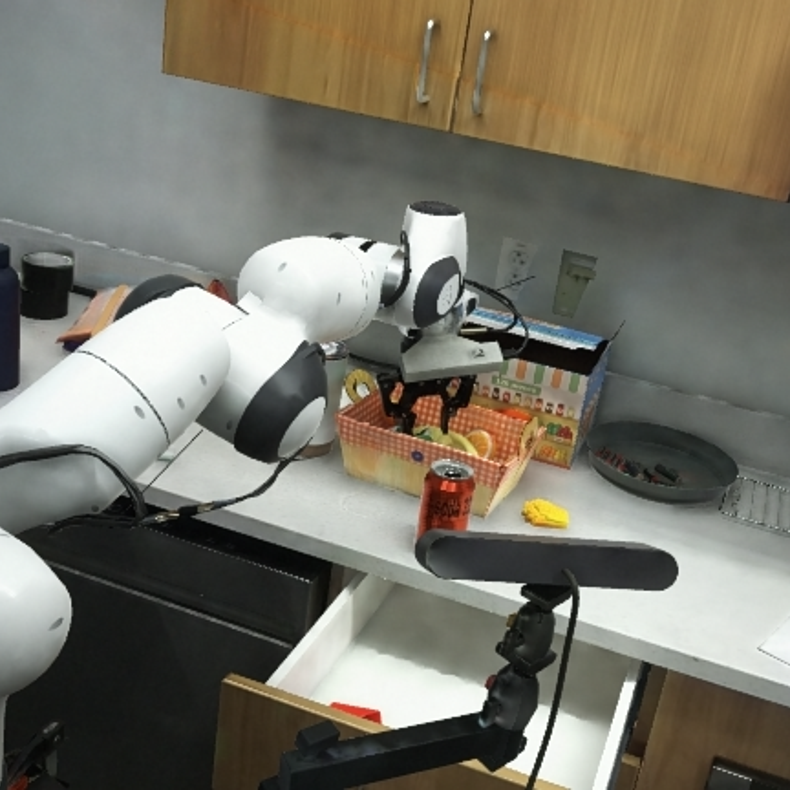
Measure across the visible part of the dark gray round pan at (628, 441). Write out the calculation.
Actual span ≈ 23.6 cm
Opposite edges: (587, 446), (733, 482)
Span in pixels = √((733 − 587)² + (482 − 446)²) = 150 px
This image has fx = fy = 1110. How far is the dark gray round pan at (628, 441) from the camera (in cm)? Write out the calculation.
Depth = focal length × actual span / span in pixels = 1110 × 23.6 / 150 = 174.6 cm
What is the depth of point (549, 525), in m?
1.558
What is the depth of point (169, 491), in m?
1.497
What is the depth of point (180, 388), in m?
0.898
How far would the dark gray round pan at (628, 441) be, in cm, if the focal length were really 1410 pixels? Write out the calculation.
Depth = focal length × actual span / span in pixels = 1410 × 23.6 / 150 = 221.8 cm
